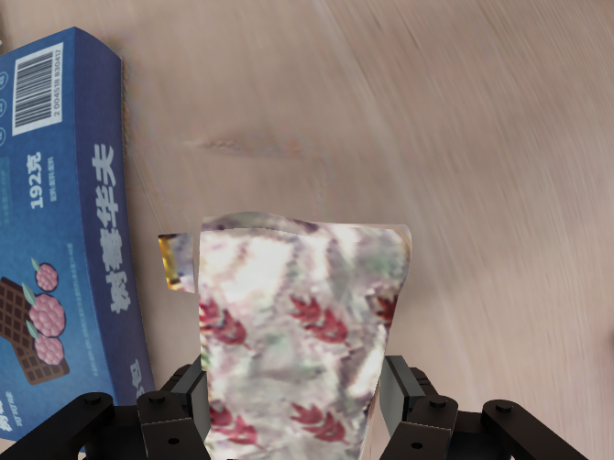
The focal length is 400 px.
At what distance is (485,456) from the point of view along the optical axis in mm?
90

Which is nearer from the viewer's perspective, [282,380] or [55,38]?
[282,380]

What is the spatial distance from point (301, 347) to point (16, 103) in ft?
0.57

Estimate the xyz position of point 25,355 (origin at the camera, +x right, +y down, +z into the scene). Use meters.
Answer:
(-0.142, 0.060, 0.161)

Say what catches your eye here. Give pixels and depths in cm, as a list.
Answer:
- blue box [25,169]: 15.6 cm

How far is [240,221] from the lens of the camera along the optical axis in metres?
0.13

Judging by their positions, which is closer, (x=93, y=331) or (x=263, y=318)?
(x=263, y=318)

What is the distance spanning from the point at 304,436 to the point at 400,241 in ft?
0.24

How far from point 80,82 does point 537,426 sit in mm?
217

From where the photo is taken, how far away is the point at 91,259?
0.16 metres

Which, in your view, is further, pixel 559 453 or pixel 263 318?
pixel 263 318

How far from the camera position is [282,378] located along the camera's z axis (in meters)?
0.13

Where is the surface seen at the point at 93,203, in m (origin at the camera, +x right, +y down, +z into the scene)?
(-0.098, -0.013, 0.169)

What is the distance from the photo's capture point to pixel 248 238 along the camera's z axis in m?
0.13

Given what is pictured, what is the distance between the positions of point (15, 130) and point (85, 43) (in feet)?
0.18

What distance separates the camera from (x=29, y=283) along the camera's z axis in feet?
0.52

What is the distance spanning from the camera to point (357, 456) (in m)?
0.13

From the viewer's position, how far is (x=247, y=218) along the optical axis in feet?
0.43
